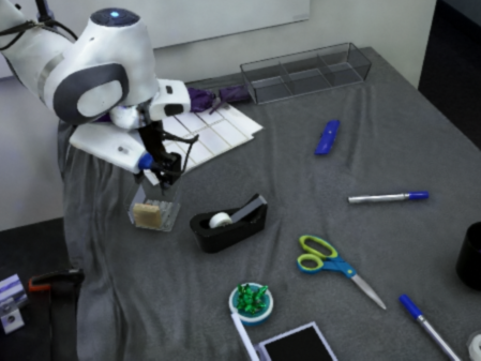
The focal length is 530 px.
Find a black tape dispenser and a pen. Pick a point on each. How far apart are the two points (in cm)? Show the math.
Black tape dispenser: at (227, 228), depth ≈ 102.3 cm
Pen: at (354, 200), depth ≈ 111.0 cm
Difference across the image ≈ 27.1 cm
Depth difference = 111.0 - 102.3 = 8.7 cm
Straight-line distance = √(difference across the image² + depth difference²) = √(27.1² + 8.7²) = 28.5 cm
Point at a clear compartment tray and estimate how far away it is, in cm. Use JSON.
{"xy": [312, 71], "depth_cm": 150.8}
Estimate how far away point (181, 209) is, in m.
1.142
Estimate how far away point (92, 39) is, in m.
0.727
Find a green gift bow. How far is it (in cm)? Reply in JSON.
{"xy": [247, 299], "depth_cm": 90.8}
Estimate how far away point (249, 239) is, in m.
1.066
